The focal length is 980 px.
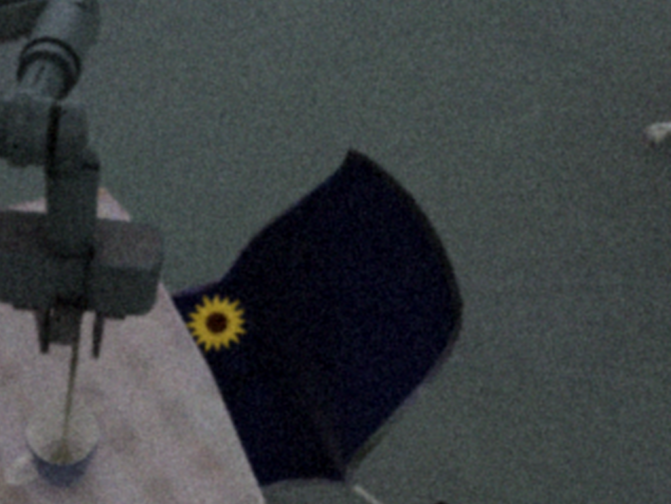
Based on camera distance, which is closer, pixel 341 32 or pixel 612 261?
pixel 612 261

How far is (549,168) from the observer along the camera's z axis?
103.53 inches

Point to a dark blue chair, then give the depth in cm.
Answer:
(316, 270), 144.2 cm

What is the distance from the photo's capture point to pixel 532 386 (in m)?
2.225

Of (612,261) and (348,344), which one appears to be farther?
(612,261)

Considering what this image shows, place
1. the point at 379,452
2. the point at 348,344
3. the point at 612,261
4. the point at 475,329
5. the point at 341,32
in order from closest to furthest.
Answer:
the point at 348,344 < the point at 379,452 < the point at 475,329 < the point at 612,261 < the point at 341,32

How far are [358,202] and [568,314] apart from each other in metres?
1.119

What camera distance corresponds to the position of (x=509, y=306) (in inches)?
92.12

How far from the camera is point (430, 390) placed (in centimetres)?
215.8

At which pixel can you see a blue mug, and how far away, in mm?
(37, 439), 1044 mm

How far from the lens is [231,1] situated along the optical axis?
2.758 metres

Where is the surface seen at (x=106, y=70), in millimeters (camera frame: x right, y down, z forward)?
(-594, -476, 2497)

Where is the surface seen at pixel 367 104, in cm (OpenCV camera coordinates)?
(7.8, -38.7, 262.7)

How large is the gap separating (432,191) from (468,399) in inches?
22.38

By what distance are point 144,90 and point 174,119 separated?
0.125 metres

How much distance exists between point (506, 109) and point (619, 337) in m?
0.706

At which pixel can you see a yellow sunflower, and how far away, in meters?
[206,320], 1.557 meters

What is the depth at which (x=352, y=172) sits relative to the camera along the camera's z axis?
1.368 meters

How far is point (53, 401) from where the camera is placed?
101.7 centimetres

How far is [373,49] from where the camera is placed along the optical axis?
275.9cm
